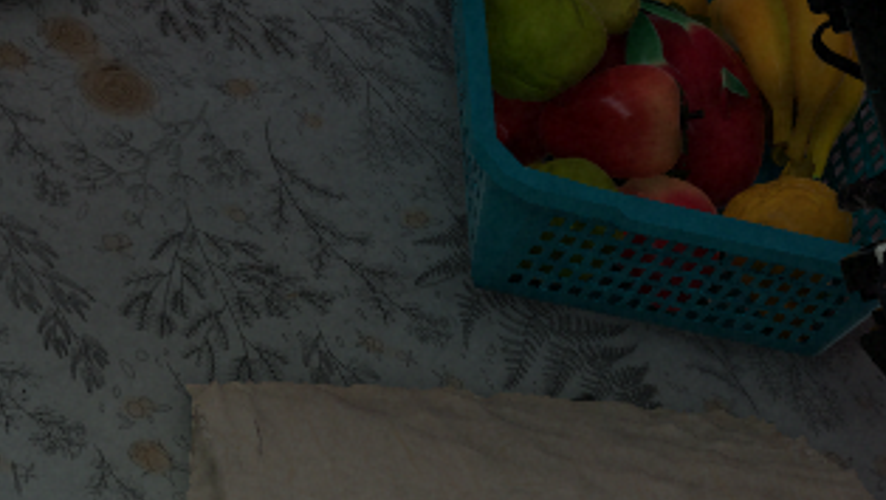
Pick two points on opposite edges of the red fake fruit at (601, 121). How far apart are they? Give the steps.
True size ≈ 7.6 cm
Endpoints: (539, 121), (687, 121)
Size in the image = 687 - 539 = 148 px
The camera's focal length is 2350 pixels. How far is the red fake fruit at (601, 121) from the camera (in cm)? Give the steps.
Depth = focal length × true size / size in the image = 2350 × 7.6 / 148 = 120.7 cm
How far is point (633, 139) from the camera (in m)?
1.180
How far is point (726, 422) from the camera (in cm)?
114.9
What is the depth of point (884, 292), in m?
0.772
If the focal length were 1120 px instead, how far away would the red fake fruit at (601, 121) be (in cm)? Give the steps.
Depth = focal length × true size / size in the image = 1120 × 7.6 / 148 = 57.5 cm
